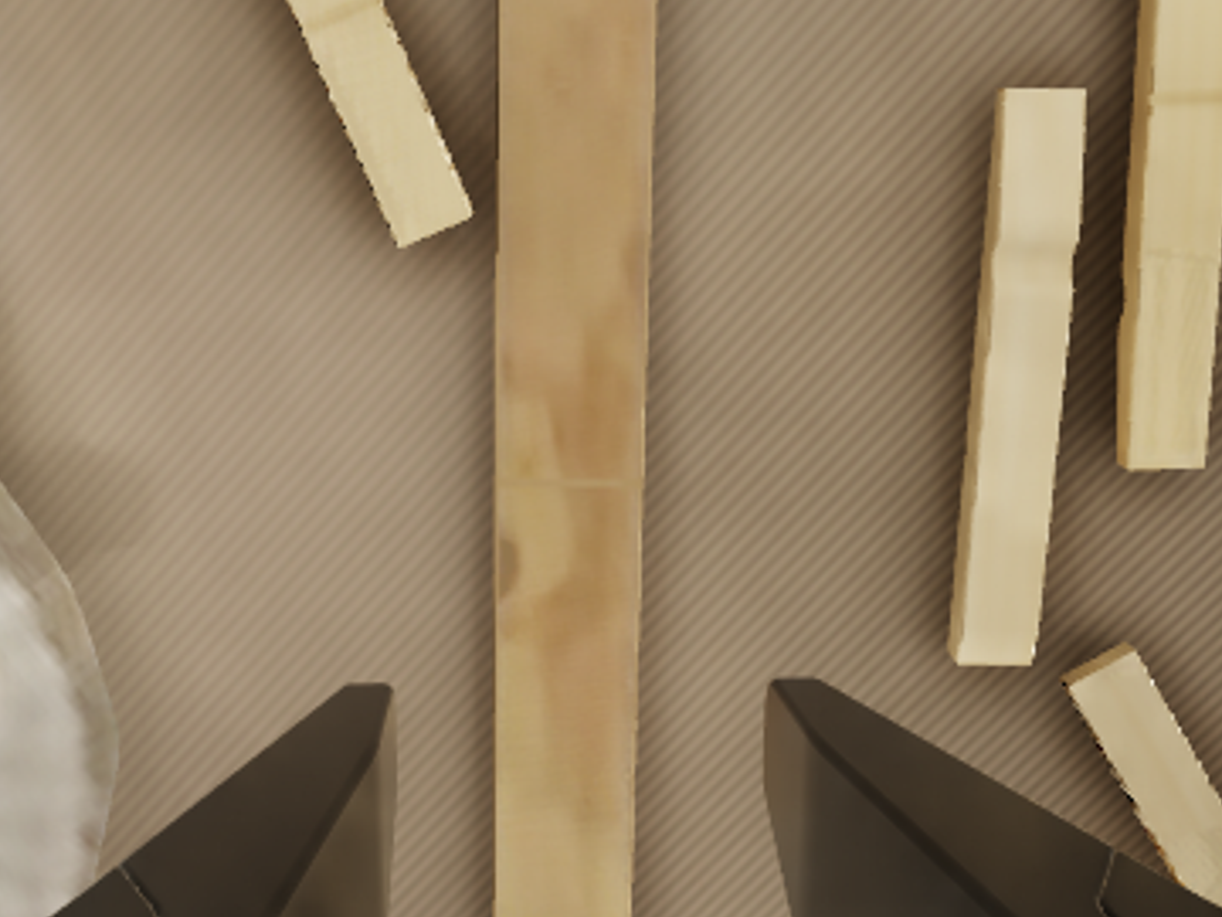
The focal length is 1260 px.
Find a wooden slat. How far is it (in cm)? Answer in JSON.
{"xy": [558, 813], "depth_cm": 17.0}
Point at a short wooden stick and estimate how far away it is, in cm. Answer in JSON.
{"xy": [1186, 140], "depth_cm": 15.1}
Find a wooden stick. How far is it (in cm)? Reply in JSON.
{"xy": [381, 69], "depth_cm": 14.9}
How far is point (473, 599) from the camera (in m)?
0.167
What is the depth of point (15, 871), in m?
0.141
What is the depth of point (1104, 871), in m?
0.070
